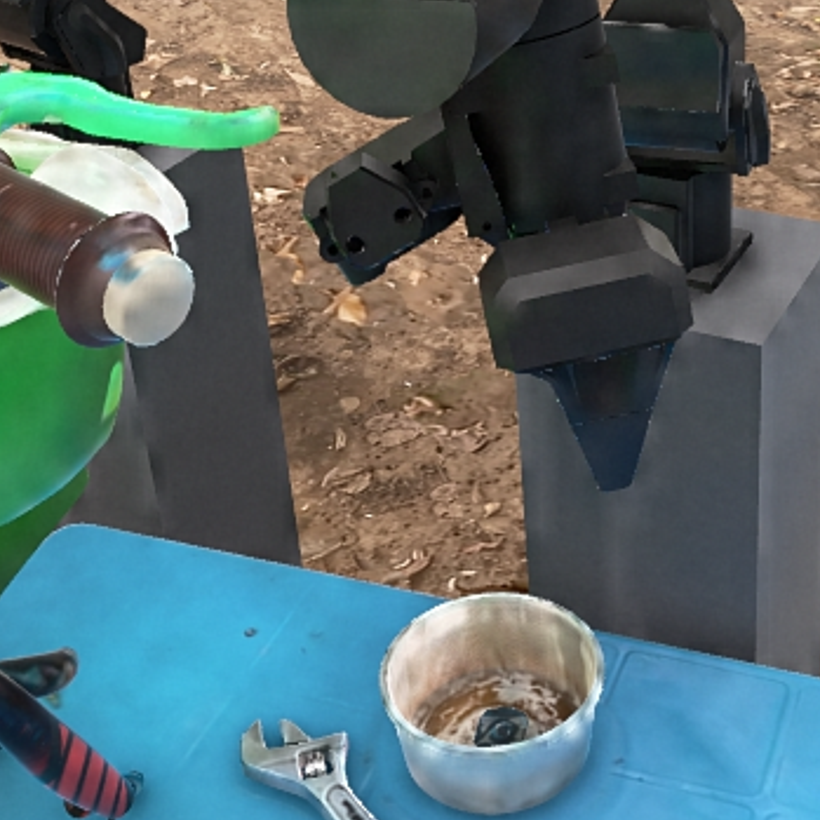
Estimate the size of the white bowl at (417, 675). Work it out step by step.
Physical size: about 11.3 cm
Opposite edges: (492, 592), (492, 815)
Size in pixels = 815 - 592 = 223 px
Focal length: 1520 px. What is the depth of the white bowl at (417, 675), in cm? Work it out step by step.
Depth = focal length * physical size / size in pixels = 1520 * 11.3 / 223 = 77.0 cm
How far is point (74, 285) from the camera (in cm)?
35.3
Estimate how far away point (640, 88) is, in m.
0.74
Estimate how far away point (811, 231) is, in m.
0.86
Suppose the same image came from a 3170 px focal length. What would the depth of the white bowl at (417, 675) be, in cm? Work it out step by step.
Depth = focal length * physical size / size in pixels = 3170 * 11.3 / 223 = 160.6 cm
